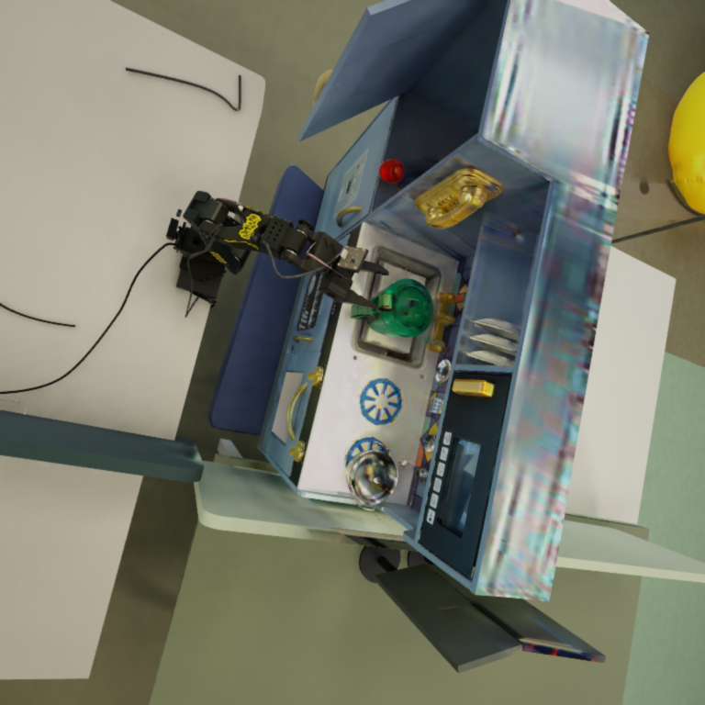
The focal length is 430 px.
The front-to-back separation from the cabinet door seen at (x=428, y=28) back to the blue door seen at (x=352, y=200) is 34.2 cm.
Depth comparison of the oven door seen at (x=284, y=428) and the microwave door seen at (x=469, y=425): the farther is the oven door.
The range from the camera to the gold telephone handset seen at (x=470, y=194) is 59.5 cm.
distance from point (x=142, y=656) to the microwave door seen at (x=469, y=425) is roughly 157.9 cm
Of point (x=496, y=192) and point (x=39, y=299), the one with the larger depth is point (x=39, y=299).
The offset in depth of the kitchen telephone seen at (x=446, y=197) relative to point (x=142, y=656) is -84.5 cm.
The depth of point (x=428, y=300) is 76.2 cm.
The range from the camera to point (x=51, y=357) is 77.3 cm.
